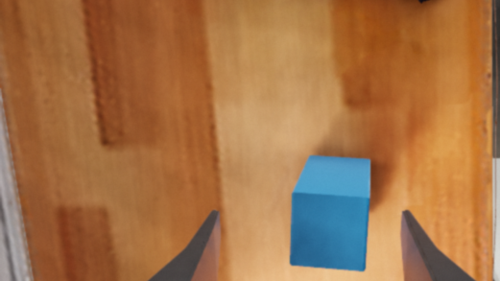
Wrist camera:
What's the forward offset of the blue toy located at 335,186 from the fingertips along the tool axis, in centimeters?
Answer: 1.3 cm
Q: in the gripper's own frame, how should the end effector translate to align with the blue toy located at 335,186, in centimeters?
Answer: Right 1.0 cm; up 1.0 cm
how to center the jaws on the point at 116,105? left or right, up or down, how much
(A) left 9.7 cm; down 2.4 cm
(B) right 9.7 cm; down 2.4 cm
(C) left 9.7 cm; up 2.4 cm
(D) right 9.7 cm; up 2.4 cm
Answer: (C)
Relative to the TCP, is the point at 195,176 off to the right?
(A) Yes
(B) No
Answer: (B)
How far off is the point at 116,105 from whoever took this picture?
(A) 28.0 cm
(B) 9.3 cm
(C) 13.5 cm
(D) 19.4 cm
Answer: (A)
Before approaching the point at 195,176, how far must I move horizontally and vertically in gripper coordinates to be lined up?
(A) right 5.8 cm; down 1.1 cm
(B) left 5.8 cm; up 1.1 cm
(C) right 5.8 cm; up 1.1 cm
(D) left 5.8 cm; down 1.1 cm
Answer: (D)
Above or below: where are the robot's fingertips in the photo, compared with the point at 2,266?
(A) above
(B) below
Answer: (A)
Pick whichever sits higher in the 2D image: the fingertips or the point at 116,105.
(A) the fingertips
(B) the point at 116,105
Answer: (B)
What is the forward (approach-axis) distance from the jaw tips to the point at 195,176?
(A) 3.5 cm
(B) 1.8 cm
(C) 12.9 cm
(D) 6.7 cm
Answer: (D)
